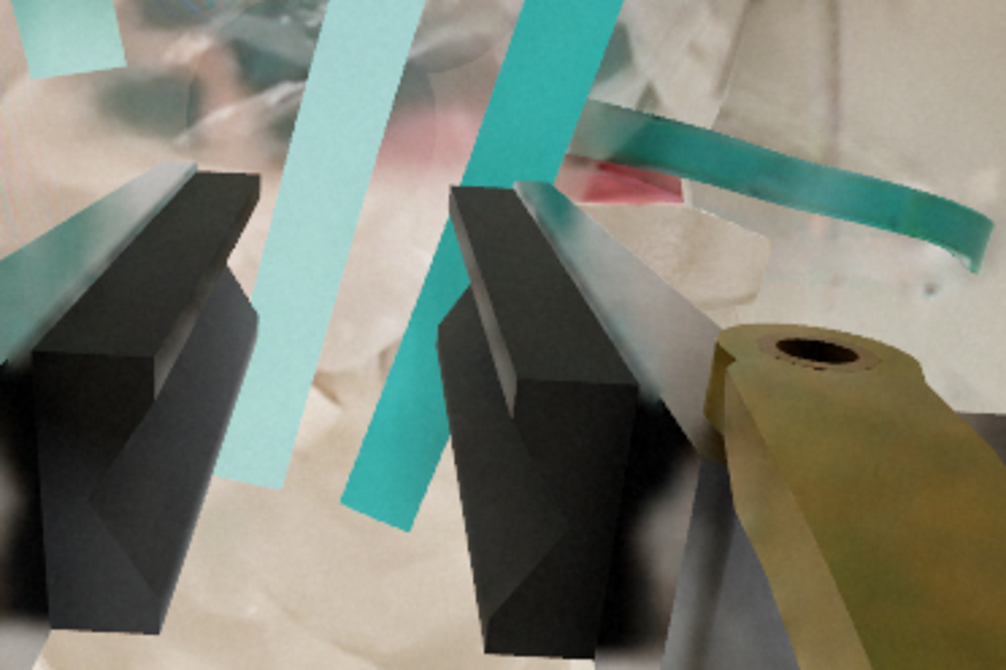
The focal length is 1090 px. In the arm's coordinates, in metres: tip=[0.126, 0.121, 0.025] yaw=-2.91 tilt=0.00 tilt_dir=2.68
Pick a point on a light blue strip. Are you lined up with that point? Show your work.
Light blue strip: at (301, 244)
Going straight down, the gripper lands at: (358, 176)
Offset right in the image ~ -0.010 m
Offset up in the image ~ -0.013 m
Image right, in the arm's axes = (cos(yaw), sin(yaw)) = (cos(-2.91), sin(-2.91)) = (-0.973, -0.230)
Image up, in the arm's axes = (-sin(yaw), cos(yaw)) = (0.230, -0.973)
Move = offset right * image right + offset up * image up = -0.010 * (-0.973, -0.230) + (-0.013) * (0.230, -0.973) = (0.007, 0.015) m
Goal = tip + move = (0.126, 0.121) + (0.007, 0.015) = (0.133, 0.136) m
Distance to move = sqrt(0.007**2 + 0.015**2) = 0.017 m
Lined up (within 0.02 m)? 0.017 < 0.02, so yes
